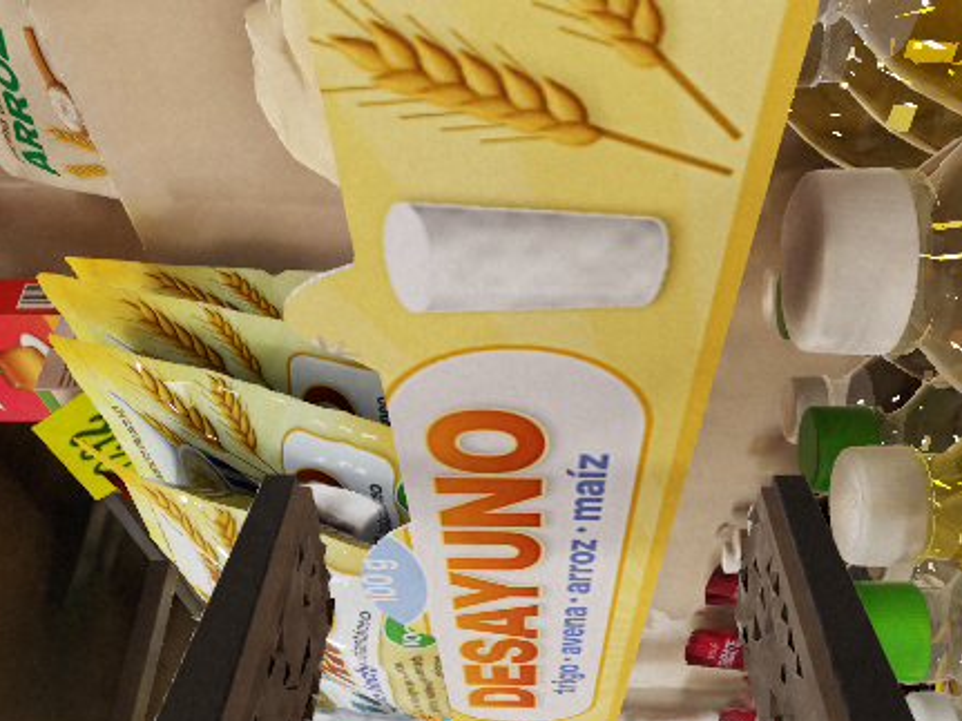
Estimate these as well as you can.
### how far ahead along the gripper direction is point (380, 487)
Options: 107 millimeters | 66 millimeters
107 millimeters

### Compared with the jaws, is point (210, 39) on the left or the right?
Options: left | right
left

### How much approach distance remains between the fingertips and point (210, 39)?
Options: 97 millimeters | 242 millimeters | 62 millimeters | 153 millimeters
153 millimeters

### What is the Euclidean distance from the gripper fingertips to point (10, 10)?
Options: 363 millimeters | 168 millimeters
363 millimeters

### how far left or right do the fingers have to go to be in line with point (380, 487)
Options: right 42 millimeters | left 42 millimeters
left 42 millimeters

